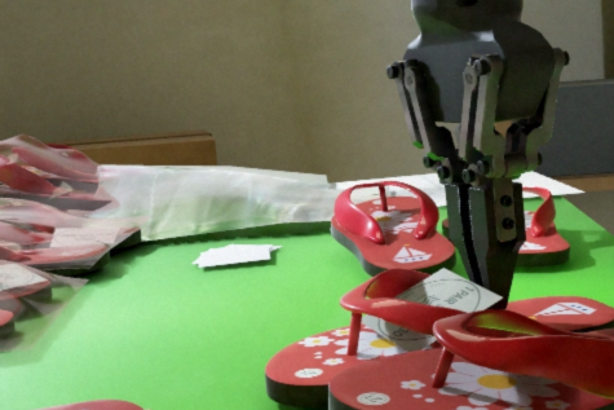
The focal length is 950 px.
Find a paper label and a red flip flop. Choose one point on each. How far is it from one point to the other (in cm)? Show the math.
Paper label: pixel (208, 259), depth ≈ 68.2 cm
Red flip flop: pixel (442, 395), depth ≈ 32.5 cm
Difference in the image plane ≈ 15.8 cm
Depth difference = 68.2 − 32.5 = 35.7 cm
Straight-line distance = √(difference in the image plane² + depth difference²) = √(15.8² + 35.7²) = 39.0 cm
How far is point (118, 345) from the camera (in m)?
0.488
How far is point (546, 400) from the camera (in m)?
0.321
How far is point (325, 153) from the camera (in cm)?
216.8
